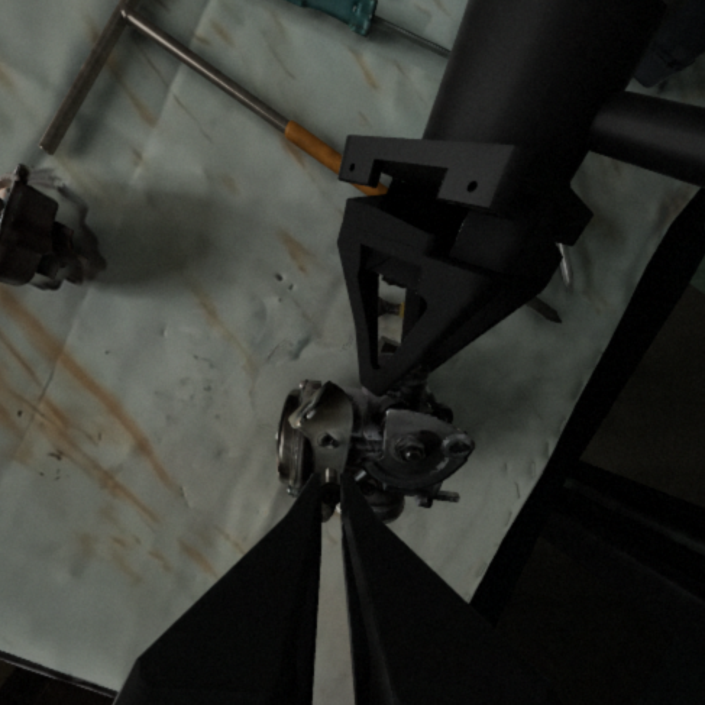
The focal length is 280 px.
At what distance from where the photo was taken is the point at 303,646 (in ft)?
0.217

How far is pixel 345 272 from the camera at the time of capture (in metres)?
0.135

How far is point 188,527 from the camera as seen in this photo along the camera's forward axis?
7.26 inches

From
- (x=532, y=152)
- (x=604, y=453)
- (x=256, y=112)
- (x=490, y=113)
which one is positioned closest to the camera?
(x=532, y=152)

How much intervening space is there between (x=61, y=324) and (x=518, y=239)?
0.253m

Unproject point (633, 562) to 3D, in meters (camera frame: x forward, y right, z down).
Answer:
(0.342, 0.291, 0.232)

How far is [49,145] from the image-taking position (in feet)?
0.504

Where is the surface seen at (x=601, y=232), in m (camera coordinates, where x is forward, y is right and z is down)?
(0.274, 0.192, -0.092)

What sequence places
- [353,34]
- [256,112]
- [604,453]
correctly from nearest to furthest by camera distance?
1. [256,112]
2. [353,34]
3. [604,453]

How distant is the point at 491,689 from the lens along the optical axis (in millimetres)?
32

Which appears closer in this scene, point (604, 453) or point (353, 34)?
point (353, 34)

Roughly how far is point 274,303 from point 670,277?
33.7cm

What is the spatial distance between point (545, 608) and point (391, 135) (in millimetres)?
1877

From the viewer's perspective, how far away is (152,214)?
0.177m

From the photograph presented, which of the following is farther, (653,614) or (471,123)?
(653,614)

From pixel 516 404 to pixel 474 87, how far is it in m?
0.222

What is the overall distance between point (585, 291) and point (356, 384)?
0.673ft

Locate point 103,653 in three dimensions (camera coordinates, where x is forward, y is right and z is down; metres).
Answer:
(0.167, -0.190, 0.228)

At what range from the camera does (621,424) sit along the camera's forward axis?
1391 mm

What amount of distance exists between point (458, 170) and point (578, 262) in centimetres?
23.7

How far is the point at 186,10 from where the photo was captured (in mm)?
183

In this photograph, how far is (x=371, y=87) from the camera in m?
0.218

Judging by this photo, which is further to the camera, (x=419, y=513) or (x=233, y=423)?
(x=419, y=513)
